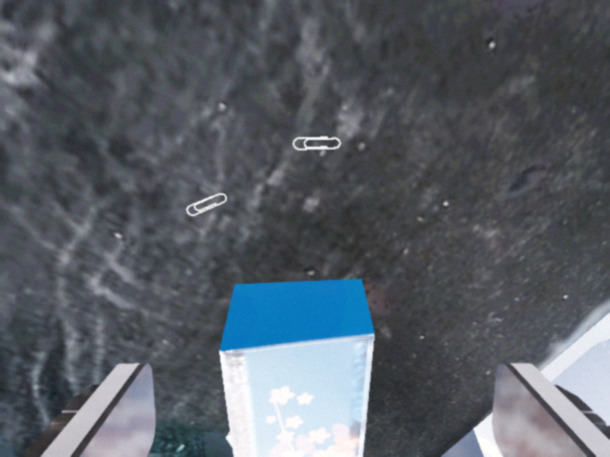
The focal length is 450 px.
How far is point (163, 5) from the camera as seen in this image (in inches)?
9.01

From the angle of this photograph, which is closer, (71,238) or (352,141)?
(352,141)

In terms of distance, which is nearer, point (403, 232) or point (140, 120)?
point (140, 120)

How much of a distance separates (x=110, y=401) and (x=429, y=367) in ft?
0.974

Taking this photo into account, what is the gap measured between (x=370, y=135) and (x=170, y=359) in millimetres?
223

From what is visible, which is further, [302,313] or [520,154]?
[520,154]

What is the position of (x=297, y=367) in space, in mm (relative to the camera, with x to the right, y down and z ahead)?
(-2, 46, 149)

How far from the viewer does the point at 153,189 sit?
27.7 centimetres

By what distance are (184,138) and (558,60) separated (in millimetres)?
210

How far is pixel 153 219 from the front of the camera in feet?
0.940

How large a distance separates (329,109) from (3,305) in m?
0.265

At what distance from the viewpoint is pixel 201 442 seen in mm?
388

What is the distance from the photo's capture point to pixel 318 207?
0.282 meters

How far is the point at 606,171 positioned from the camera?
27.1 cm

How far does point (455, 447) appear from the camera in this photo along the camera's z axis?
0.668 m

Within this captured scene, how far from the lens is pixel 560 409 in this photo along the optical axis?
8.9 centimetres

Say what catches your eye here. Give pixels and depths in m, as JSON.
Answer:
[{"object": "long blue box", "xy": [312, 389], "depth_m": 0.155}]

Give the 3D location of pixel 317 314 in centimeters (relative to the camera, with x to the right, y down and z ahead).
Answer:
(0.4, 3.0, 15.7)
